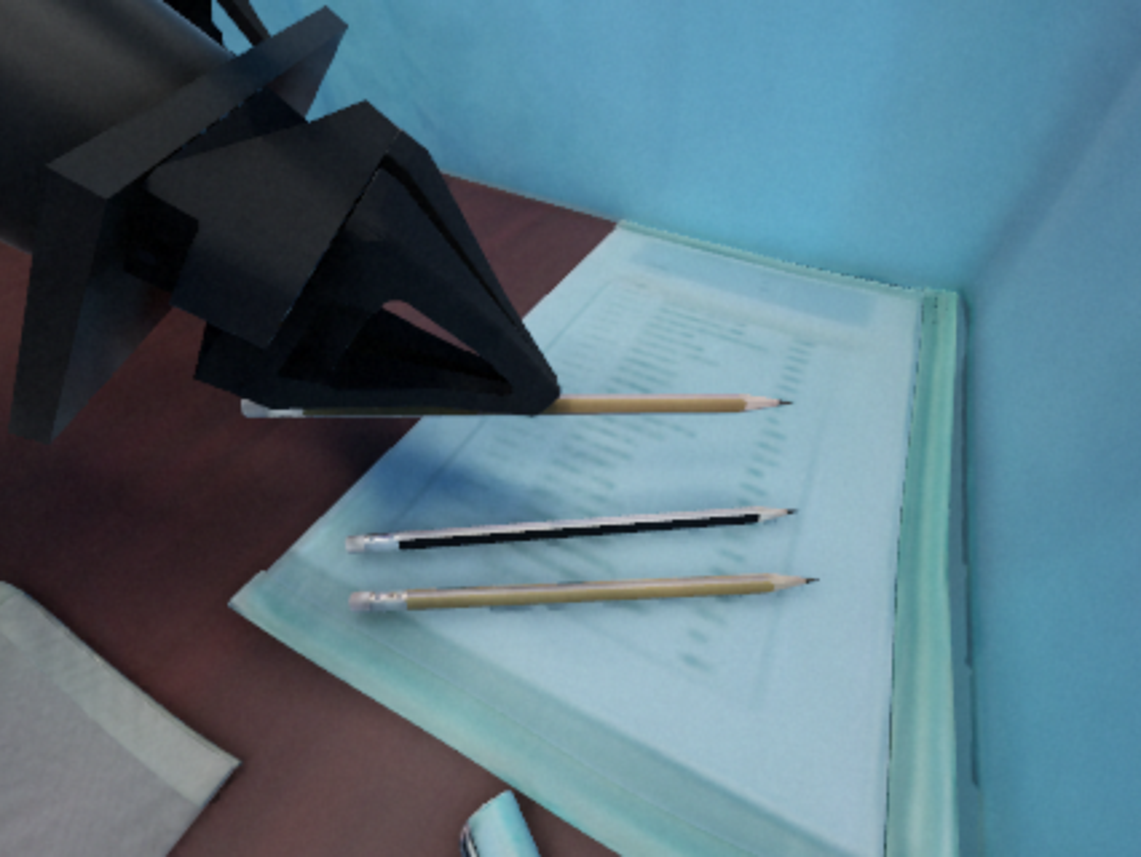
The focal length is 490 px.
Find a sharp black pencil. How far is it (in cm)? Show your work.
Location: (397, 539)
Edge pixels: (345, 544), (795, 513)
Span in the image = sqrt((795 - 345)**2 + (544 - 513)**2) = 451 px
Real span ~ 17.2 cm
Distance = focal length * real span / span in the image = 490 * 17.2 / 451 = 18.7 cm
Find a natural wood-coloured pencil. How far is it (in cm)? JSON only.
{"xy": [687, 400], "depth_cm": 16.7}
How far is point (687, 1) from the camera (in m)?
0.266
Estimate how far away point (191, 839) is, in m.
0.128
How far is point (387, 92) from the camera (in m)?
0.389
